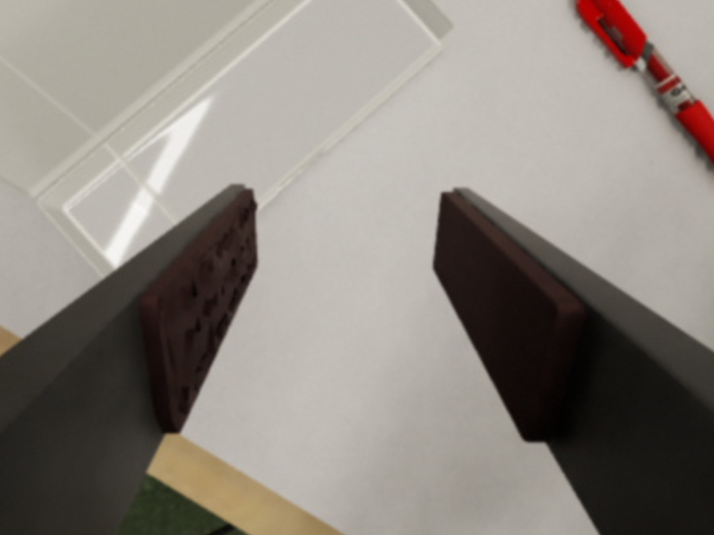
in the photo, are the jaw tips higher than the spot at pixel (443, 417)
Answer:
Yes.
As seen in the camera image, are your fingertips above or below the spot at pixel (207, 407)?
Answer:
Above.
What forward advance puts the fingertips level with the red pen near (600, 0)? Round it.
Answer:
~6 in.
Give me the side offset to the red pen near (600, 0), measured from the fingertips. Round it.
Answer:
Right: 5 in.
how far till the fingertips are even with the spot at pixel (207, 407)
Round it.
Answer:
~3 in.
